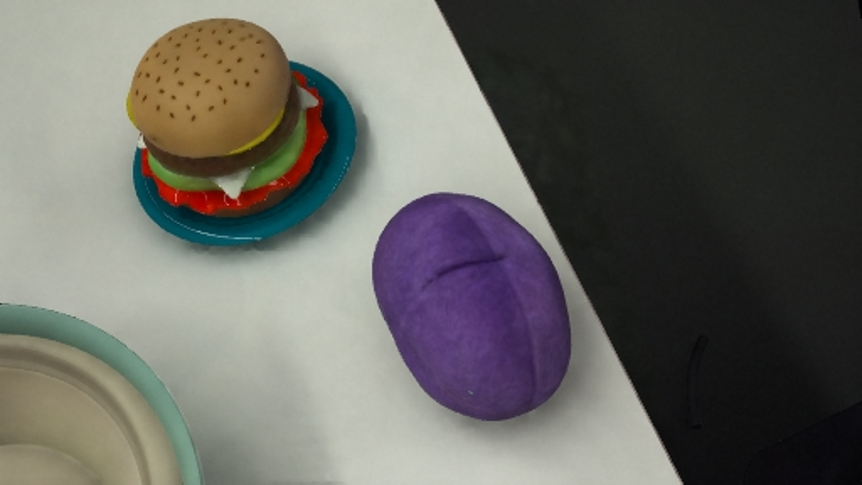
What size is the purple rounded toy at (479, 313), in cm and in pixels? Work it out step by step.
Actual size ≈ 8.6 cm
Edges: (421, 197), (528, 412)
Size in the image = sqrt((528 - 421)^2 + (412 - 197)^2) = 240 px
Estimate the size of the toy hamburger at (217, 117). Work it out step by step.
Actual size ≈ 8.2 cm
Edges: (154, 40), (284, 198)
Size in the image = sqrt((284 - 154)^2 + (198 - 40)^2) = 205 px
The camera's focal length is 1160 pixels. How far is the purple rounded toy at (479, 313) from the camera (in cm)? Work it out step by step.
Distance from the camera = focal length * actual size / size in the image = 1160 * 8.6 / 240 = 41.6 cm
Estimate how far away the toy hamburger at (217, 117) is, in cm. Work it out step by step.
Distance from the camera = focal length * actual size / size in the image = 1160 * 8.2 / 205 = 46.4 cm
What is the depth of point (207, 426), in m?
0.45
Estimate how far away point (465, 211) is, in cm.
41.0
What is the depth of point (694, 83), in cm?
147.4
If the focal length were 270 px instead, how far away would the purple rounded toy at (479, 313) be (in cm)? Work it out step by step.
Distance from the camera = focal length * actual size / size in the image = 270 * 8.6 / 240 = 9.7 cm
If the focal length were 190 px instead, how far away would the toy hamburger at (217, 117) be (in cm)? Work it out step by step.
Distance from the camera = focal length * actual size / size in the image = 190 * 8.2 / 205 = 7.6 cm
